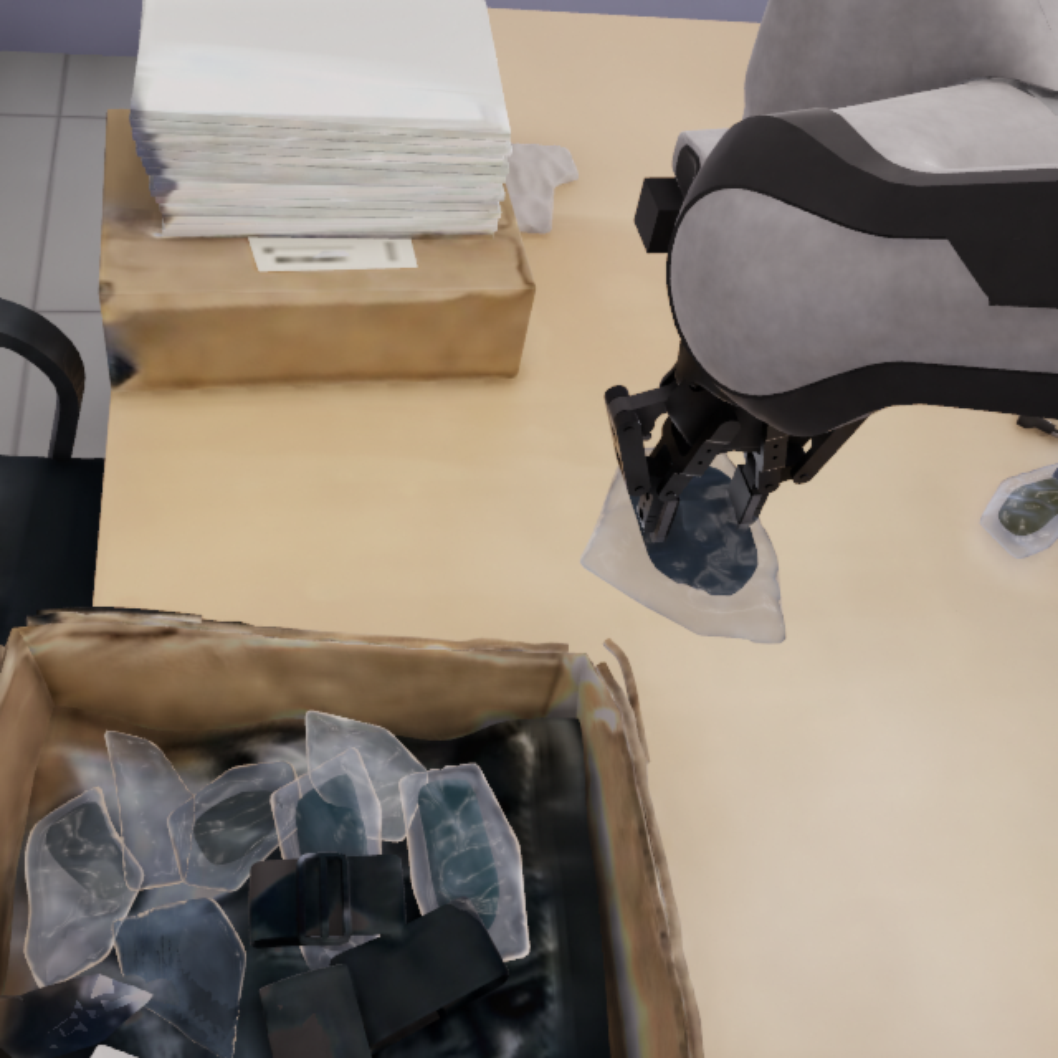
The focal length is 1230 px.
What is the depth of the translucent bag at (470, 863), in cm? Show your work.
Physical span ≈ 5.9 cm
Endpoints: (410, 870), (520, 859)
Span in pixels = √((520 - 410)² + (870 - 859)²) = 111 px
Distance from the camera = focal length · physical span / span in pixels = 1230 · 5.9 / 111 = 65.4 cm
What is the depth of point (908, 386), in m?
0.341
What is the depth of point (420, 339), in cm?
102.6
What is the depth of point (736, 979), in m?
0.765
